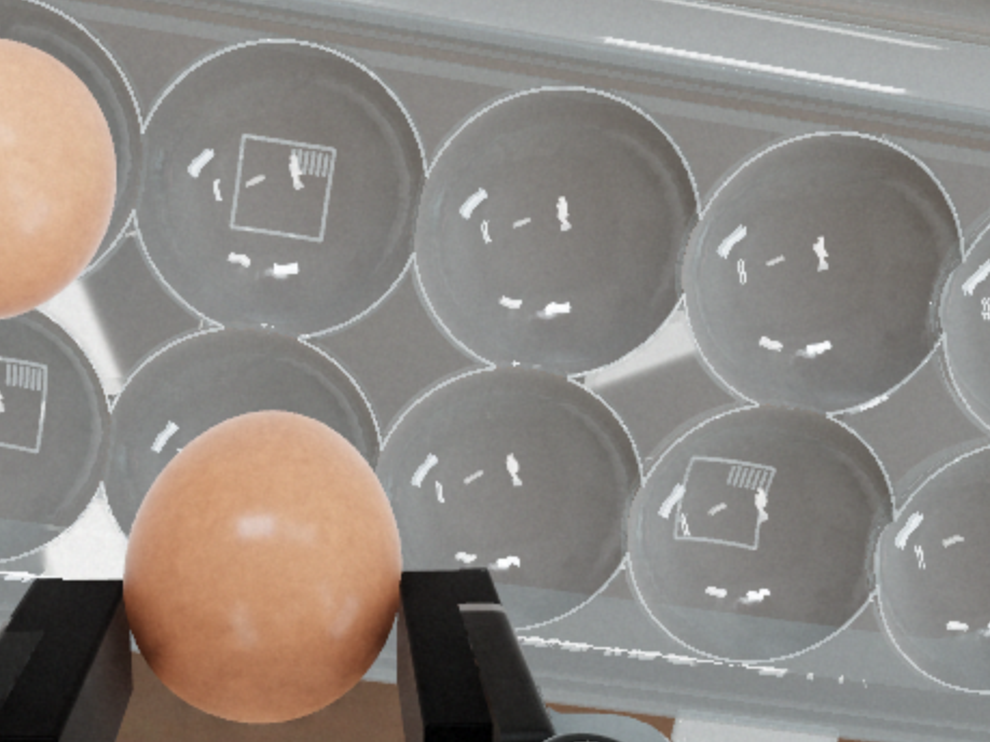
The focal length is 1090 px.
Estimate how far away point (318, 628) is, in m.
0.143
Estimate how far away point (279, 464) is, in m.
0.151
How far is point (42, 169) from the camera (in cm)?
15.2
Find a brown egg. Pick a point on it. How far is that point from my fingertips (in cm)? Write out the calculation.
Where the fingertips would meet: at (265, 623), depth: about 16.5 cm
Brown egg: at (234, 520), depth: about 14.4 cm
Forward = object depth - fingertip depth = 14.4 - 16.5 = -2.1 cm
Right of the fingertips: about -0.2 cm
Down from the fingertips: about -1.9 cm
Distance = sqrt(forward^2 + right^2 + down^2) = sqrt((-2.1)^2 + (-0.2)^2 + (-1.9)^2) = 2.8 cm
